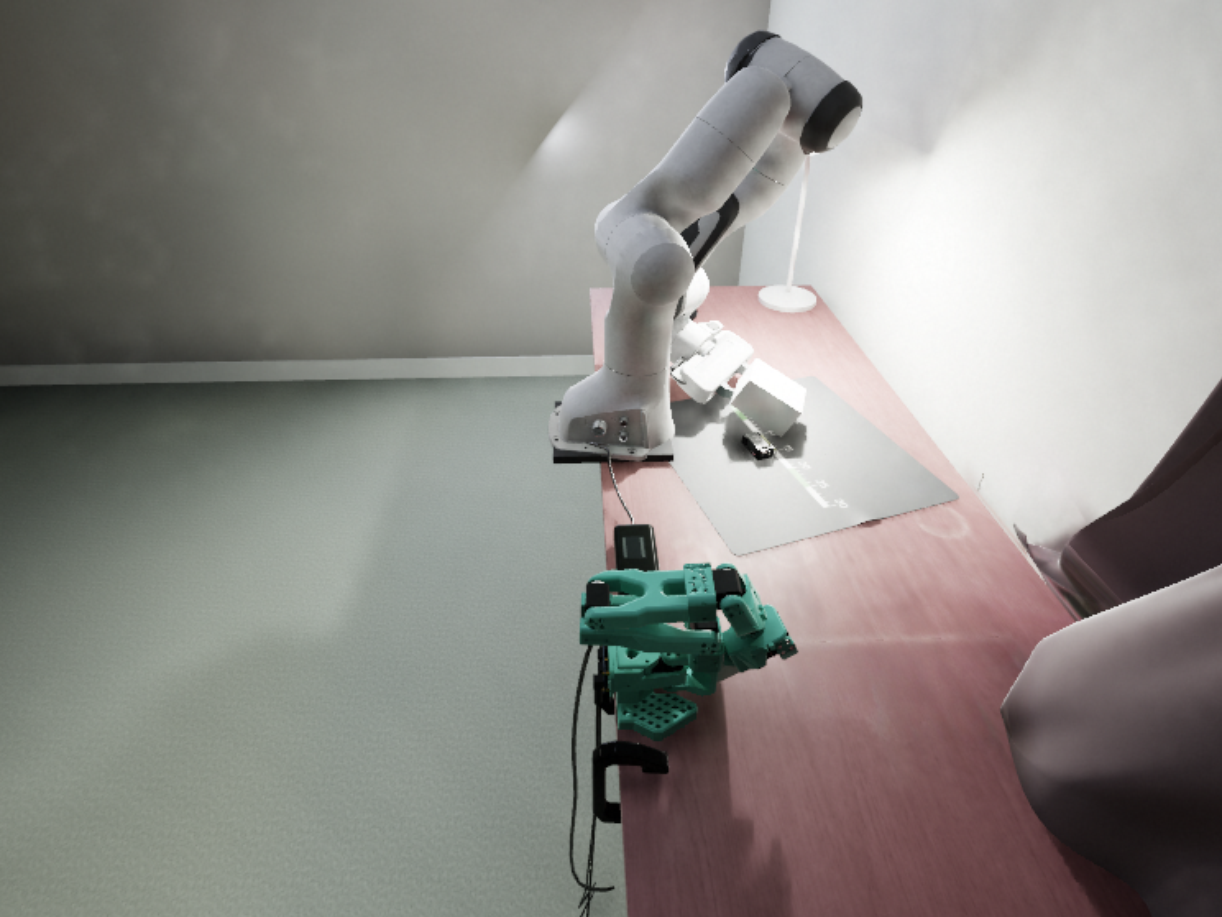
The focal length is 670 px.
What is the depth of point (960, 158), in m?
1.12
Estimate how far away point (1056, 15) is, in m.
0.89
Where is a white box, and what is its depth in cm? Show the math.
Pixel: (769, 400)
Edges: (739, 378), (799, 417)
Span in the image = sqrt((799 - 739)^2 + (417 - 378)^2) = 72 px
Real span ≈ 13.0 cm
Depth = focal length * real span / span in the image = 670 * 13.0 / 72 = 121.0 cm
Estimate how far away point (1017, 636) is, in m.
0.83
